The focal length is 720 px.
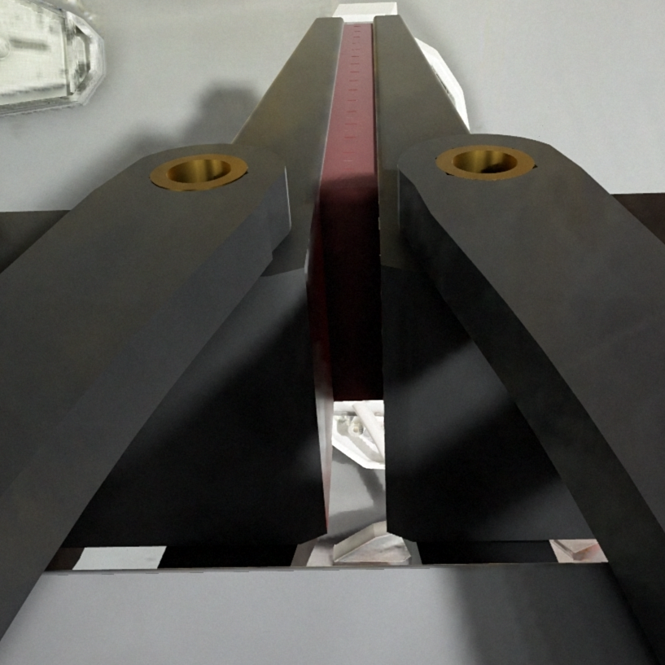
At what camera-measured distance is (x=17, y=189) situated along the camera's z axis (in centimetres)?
19.8

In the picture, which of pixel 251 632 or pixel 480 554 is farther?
pixel 480 554

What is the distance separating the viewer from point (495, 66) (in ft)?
0.605

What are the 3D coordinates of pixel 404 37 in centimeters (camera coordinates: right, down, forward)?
(1.0, -4.1, 9.7)

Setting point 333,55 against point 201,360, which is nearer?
point 201,360

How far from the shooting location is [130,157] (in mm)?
194

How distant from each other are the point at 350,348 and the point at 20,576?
0.137 feet

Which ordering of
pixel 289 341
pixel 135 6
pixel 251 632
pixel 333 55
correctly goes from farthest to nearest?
pixel 135 6 → pixel 333 55 → pixel 289 341 → pixel 251 632

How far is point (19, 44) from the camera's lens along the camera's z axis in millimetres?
187

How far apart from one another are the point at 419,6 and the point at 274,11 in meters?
0.038

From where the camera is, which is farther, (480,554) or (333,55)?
(333,55)

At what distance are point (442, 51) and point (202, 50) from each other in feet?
0.206

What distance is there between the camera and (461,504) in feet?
0.172

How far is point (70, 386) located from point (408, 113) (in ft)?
0.166

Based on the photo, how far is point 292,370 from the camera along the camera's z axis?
4.7 cm

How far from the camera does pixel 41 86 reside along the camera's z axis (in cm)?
18.9

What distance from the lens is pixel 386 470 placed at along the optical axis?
0.171 feet

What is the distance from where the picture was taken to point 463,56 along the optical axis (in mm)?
184

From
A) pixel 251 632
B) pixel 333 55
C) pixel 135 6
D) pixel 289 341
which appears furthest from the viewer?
pixel 135 6

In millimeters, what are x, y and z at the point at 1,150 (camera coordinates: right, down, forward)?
(-89, -49, 196)

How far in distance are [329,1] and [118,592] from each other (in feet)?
0.606

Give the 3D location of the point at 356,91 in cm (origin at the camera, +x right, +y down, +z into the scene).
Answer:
(0.3, -2.7, 7.9)

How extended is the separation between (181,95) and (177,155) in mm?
154
